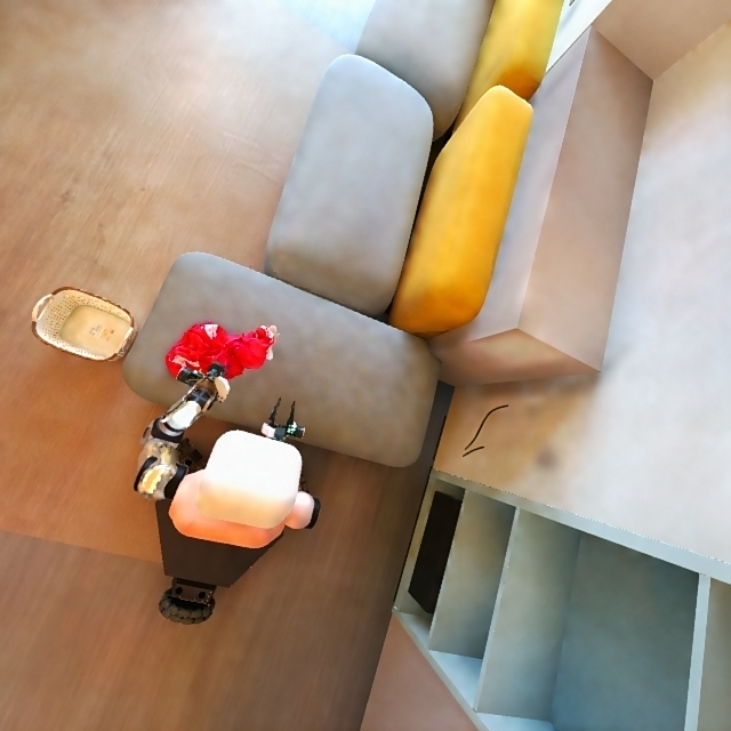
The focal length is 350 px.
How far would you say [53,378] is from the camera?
1.38 meters

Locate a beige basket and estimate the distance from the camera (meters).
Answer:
(120,331), 1.463 meters

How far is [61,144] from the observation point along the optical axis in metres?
1.48

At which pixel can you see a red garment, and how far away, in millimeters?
[239, 351], 1018 millimeters

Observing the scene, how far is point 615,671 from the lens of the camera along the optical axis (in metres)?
1.09

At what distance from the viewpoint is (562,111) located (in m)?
1.33

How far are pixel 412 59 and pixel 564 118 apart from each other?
0.90 m

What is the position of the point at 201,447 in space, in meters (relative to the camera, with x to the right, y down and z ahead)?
(-0.720, 0.359, 1.524)

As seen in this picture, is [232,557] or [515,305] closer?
[515,305]

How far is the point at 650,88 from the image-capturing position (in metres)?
1.47

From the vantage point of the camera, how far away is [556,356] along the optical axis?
1177 mm

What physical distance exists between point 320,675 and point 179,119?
2.67 m

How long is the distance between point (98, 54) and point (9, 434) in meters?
1.69

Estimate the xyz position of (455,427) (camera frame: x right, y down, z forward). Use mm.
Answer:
(476, 330, 1840)

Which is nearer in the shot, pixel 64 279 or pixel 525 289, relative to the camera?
pixel 525 289

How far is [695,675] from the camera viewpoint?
71.7 centimetres

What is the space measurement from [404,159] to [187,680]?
2.44m

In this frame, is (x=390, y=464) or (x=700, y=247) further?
(x=390, y=464)

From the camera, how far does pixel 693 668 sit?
2.370 feet
